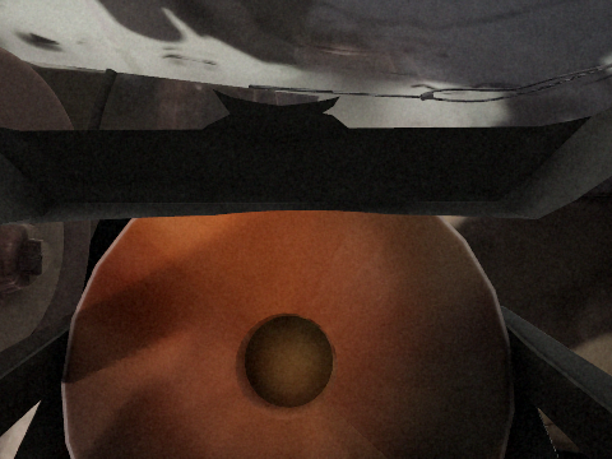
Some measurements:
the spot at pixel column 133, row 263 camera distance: 91mm.
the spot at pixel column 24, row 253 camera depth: 167mm.
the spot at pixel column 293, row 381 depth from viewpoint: 99mm.
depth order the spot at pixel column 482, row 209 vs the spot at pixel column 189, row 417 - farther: The spot at pixel column 189, row 417.
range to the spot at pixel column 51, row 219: 16mm.
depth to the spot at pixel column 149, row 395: 85mm.
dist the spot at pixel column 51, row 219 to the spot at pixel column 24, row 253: 179mm.
